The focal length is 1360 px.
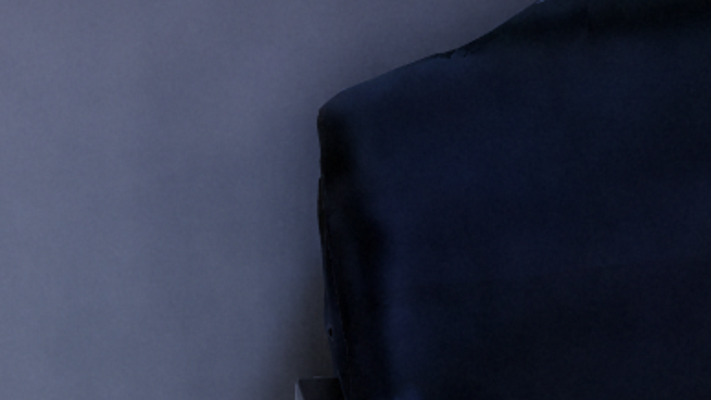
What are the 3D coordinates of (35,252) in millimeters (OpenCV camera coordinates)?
(-42, 7, 176)

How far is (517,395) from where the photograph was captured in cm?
16.1

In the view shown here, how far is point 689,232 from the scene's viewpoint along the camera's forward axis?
163 mm

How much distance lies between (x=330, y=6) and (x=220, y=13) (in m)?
0.01

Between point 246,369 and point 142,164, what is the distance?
1.31 inches

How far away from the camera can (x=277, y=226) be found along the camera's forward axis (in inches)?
7.26

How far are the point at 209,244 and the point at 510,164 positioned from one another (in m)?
0.05

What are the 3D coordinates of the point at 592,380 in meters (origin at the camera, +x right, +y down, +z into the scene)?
(0.028, 0.022, 0.164)

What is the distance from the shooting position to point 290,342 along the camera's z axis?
0.19 m

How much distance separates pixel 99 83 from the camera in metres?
0.17

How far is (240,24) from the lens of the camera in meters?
0.18

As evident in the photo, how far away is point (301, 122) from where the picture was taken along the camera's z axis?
0.18 m

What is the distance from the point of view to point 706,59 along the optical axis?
0.527 ft

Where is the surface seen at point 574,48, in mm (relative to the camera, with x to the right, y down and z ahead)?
(24, -17, 155)

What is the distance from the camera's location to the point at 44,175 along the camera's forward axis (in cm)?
17.4

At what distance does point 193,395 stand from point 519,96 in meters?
0.07

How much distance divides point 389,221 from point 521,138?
0.058ft
